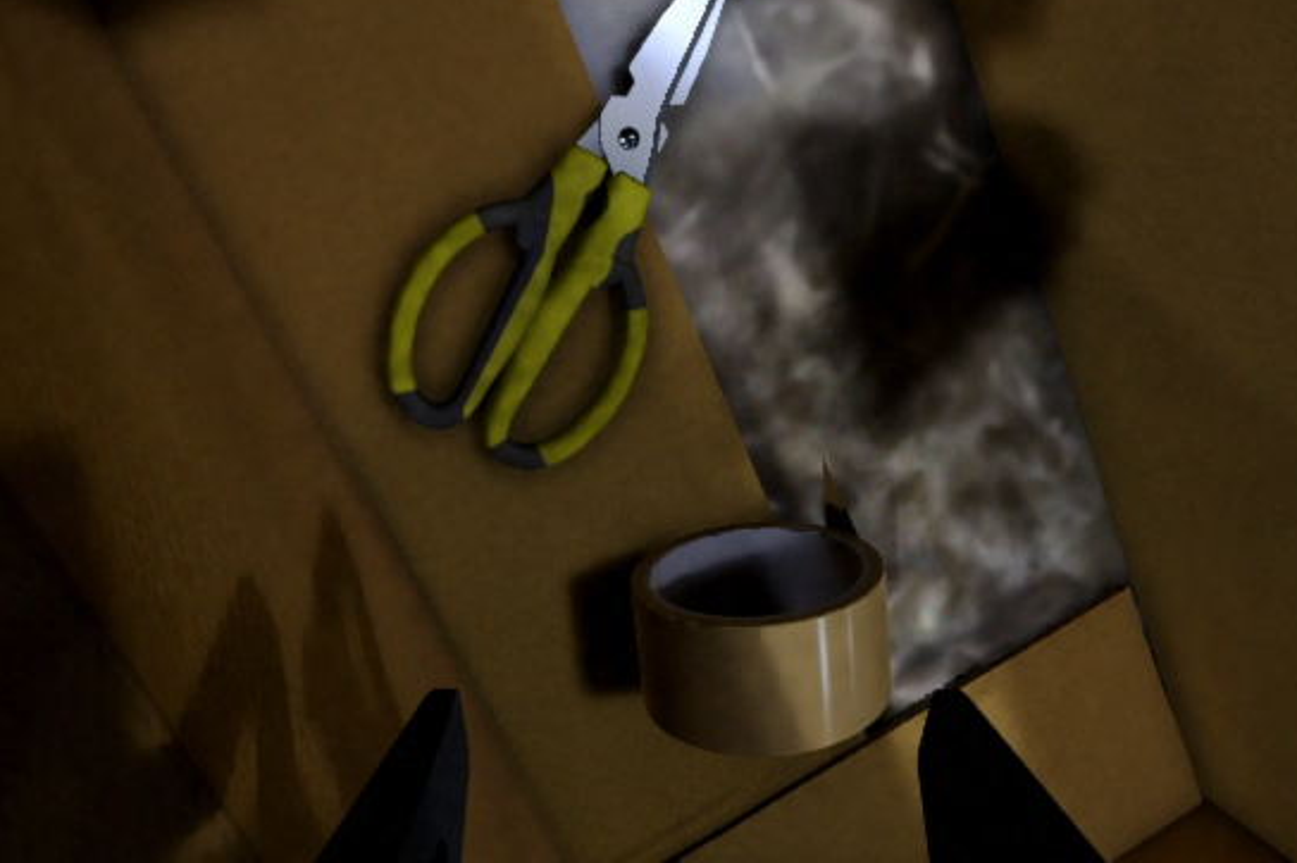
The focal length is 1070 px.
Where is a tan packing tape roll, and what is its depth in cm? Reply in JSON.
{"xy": [804, 675], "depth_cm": 34.6}
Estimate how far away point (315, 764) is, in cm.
17.7
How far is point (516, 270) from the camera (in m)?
0.376
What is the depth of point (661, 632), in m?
0.360
